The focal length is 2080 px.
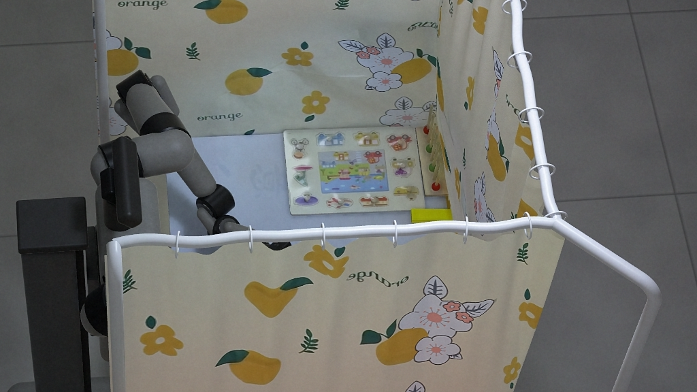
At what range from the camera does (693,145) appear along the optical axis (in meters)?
5.543

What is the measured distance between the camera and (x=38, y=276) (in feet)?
12.701

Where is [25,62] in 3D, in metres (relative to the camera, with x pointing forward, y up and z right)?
(5.530, 0.356, -0.860)

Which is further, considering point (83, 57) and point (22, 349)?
point (83, 57)

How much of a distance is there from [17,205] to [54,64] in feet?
5.742

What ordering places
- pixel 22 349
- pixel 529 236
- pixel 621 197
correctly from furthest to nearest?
1. pixel 621 197
2. pixel 22 349
3. pixel 529 236

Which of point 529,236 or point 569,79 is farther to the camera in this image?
point 569,79

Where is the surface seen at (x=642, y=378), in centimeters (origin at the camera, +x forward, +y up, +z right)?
(514.4, -45.3, 72.7)

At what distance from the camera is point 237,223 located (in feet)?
14.071

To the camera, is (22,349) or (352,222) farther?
(22,349)

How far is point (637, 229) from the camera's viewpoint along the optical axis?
5.384 m

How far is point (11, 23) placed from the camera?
5597 mm

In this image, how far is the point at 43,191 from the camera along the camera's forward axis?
531.2 centimetres

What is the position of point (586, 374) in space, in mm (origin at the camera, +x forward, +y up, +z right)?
(5138, -442, 589)

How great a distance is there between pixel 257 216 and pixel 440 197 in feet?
1.315

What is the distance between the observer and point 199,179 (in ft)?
13.982

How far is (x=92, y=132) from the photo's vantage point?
17.792 feet

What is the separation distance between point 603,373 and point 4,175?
63.09 inches

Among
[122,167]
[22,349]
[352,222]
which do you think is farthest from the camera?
[22,349]

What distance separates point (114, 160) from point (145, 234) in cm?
63.2

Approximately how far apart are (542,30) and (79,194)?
136.3 cm

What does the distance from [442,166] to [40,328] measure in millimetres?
946

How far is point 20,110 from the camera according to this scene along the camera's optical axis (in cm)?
544.4
